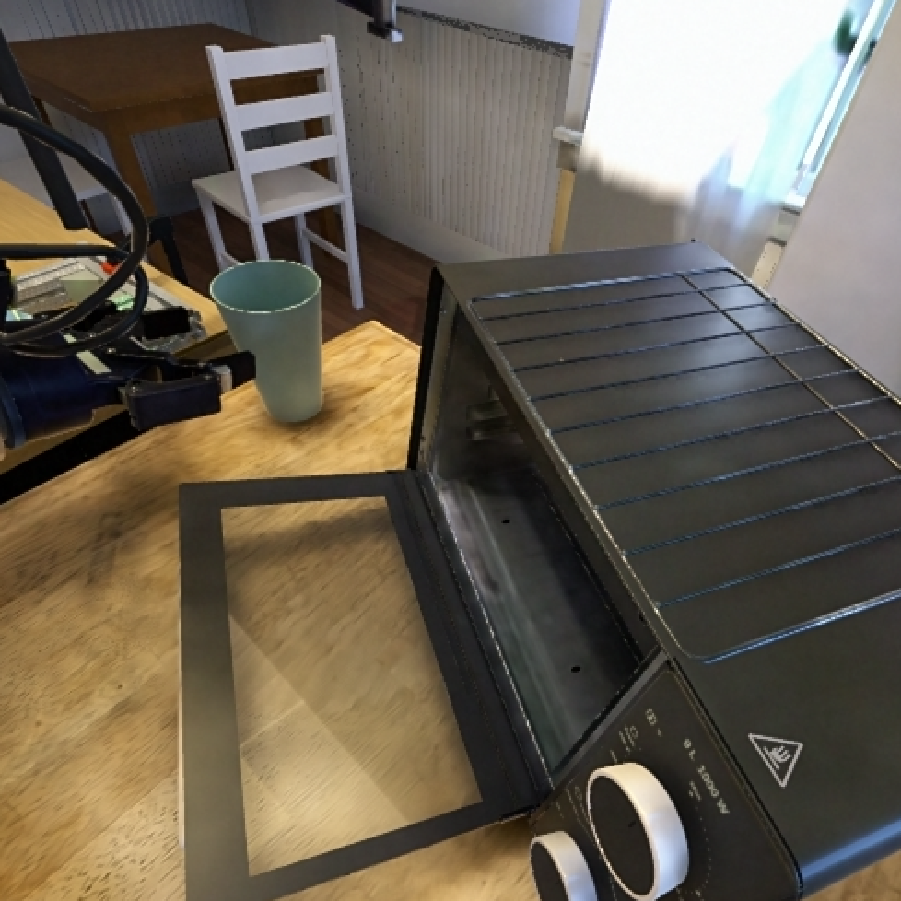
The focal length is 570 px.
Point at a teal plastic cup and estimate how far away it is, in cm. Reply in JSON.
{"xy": [255, 314], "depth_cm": 45.1}
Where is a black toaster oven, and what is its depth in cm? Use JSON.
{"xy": [304, 697], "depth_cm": 33.4}
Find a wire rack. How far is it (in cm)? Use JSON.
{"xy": [861, 373], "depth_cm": 30.9}
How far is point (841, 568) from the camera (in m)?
0.222
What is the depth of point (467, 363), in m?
0.400
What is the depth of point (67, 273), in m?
0.757
